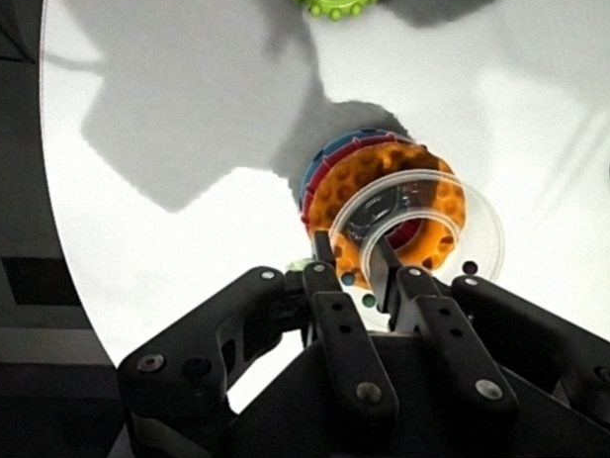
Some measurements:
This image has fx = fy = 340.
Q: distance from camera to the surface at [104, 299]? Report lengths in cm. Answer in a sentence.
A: The distance between the lens and the surface at [104, 299] is 29.0 cm.
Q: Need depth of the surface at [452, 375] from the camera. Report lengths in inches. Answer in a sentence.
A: The distance from the camera to the surface at [452, 375] is 2.9 in.
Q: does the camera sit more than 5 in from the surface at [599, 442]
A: no
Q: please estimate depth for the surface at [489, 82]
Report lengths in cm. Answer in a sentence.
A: The range from the camera to the surface at [489, 82] is 23.1 cm.
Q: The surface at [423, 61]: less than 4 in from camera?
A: no
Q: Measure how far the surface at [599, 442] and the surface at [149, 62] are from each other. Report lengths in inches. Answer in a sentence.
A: The surface at [599, 442] and the surface at [149, 62] are 10.4 in apart.
